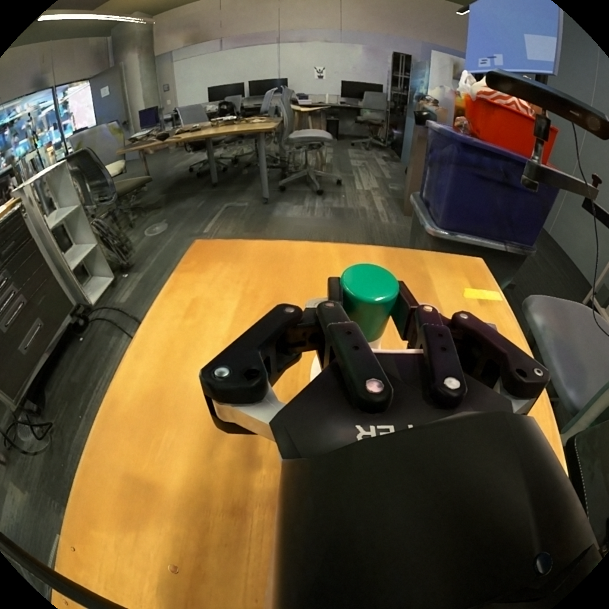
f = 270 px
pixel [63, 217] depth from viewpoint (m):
1.047
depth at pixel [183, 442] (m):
0.241
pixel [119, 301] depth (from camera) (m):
1.450
